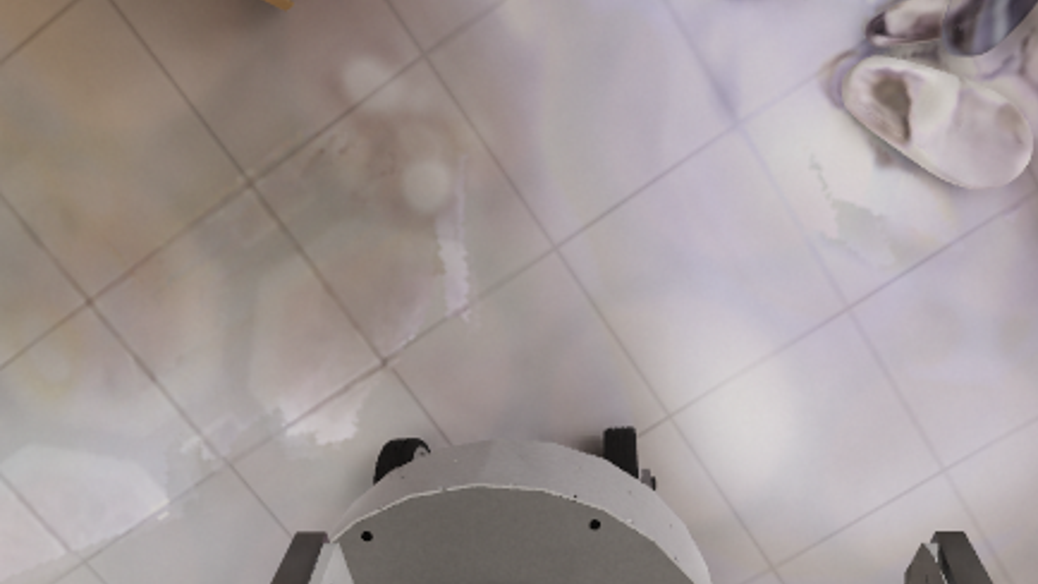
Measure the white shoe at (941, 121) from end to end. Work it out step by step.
True size ≈ 27.0 cm
Edges: (845, 74), (1026, 164)
Size in pixels = √((1026 - 845)² + (164 - 74)²) = 202 px
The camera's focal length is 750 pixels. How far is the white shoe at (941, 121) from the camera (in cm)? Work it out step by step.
Depth = focal length × true size / size in pixels = 750 × 27.0 / 202 = 100.2 cm
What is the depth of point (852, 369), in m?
1.11
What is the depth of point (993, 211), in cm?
105.2
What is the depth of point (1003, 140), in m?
0.98
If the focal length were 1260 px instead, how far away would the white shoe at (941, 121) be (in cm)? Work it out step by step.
Depth = focal length × true size / size in pixels = 1260 × 27.0 / 202 = 168.4 cm
